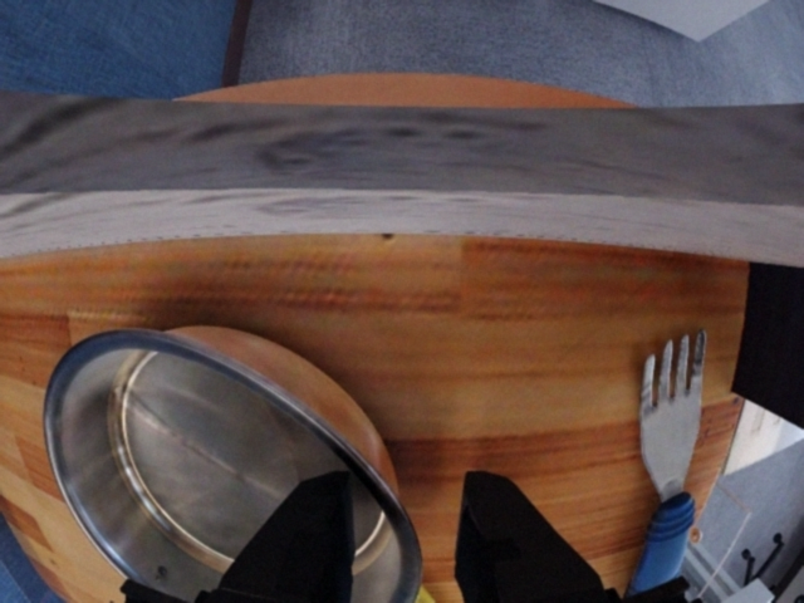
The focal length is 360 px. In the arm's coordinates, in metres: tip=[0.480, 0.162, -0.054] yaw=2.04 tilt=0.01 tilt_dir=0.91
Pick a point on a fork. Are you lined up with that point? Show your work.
Fork: pixel (677, 432)
Going straight down, the gripper lands at: (404, 484)
Offset right in the picture ≈ 0.085 m
Offset up in the picture ≈ 0.009 m
Picture right, in the arm's axes = (cos(yaw), sin(yaw)) = (cos(2.04), sin(2.04)) = (-0.452, 0.892)
Picture up, in the arm's axes = (-sin(yaw), cos(yaw)) = (-0.892, -0.452)
Move = offset right * picture right + offset up * picture up = 0.085 * (-0.452, 0.892) + 0.009 * (-0.892, -0.452) = (-0.046, 0.072) m
Goal = tip + move = (0.480, 0.162) + (-0.046, 0.072) = (0.434, 0.234) m
Length of the move = sqrt((-0.046)^2 + 0.072^2) = 0.085 m
Lined up (within 0.02 m)? 0.085 >= 0.02, so no
